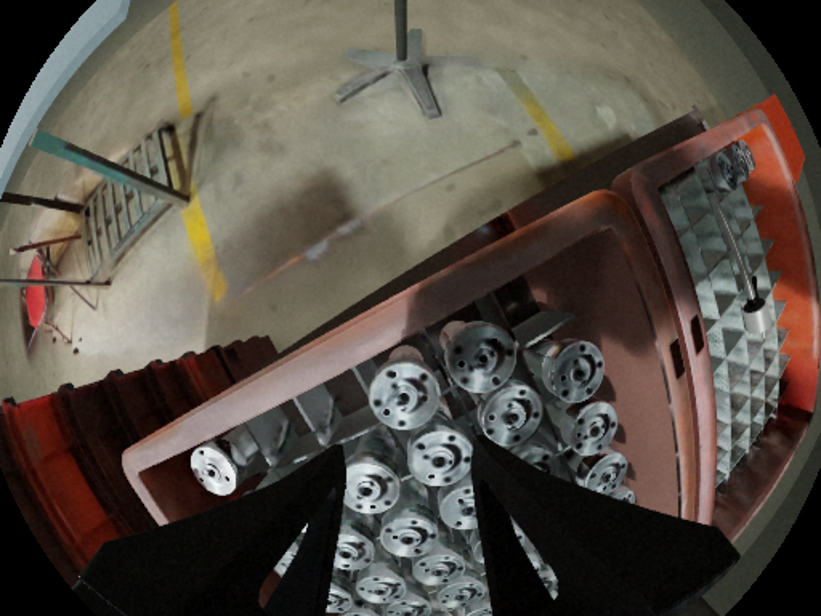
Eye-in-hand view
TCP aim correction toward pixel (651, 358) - 123 mm to the right / 15 mm up
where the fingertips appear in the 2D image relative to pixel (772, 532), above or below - above
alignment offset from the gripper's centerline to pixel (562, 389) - 84 mm to the right / 11 mm down
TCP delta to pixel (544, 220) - 54 mm to the right / 75 mm up / 40 mm forward
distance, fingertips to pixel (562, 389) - 104 mm
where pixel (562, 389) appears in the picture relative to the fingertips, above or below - above
